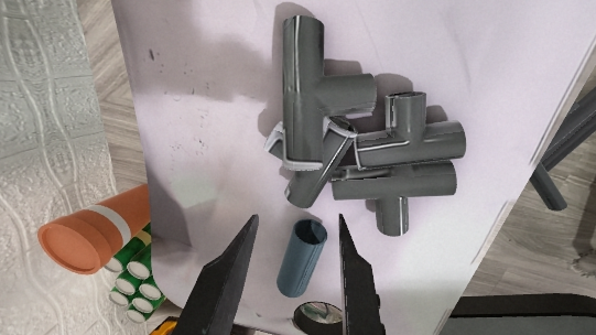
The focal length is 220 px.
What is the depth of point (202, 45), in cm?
19.6
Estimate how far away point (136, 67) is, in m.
0.211
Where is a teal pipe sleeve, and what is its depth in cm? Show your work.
Pixel: (298, 276)
Edges: (285, 295), (315, 220)
Apparent size = sqrt((315 - 285)**2 + (295 - 220)**2) = 81 px
Physical size ~ 8.7 cm
Depth = focal length * physical size / apparent size = 220 * 8.7 / 81 = 23.6 cm
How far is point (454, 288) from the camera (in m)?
0.257
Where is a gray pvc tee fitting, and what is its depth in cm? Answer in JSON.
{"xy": [392, 183], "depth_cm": 18.6}
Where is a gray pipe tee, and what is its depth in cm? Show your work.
Pixel: (398, 136)
Edges: (404, 92), (412, 164)
Apparent size = sqrt((412 - 404)**2 + (164 - 92)**2) = 72 px
Physical size ~ 5.9 cm
Depth = focal length * physical size / apparent size = 220 * 5.9 / 72 = 18.0 cm
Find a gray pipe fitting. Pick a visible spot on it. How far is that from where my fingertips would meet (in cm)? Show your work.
Where the fingertips would meet: at (298, 216), depth ~ 12.6 cm
Gray pipe fitting: at (314, 98), depth ~ 15.8 cm
Forward = object depth - fingertip depth = 15.8 - 12.6 = 3.2 cm
Right of the fingertips ~ 0.7 cm
Down from the fingertips ~ -7.3 cm
Distance = sqrt(forward**2 + right**2 + down**2) = sqrt(3.2**2 + 0.7**2 + (-7.3)**2) = 8.0 cm
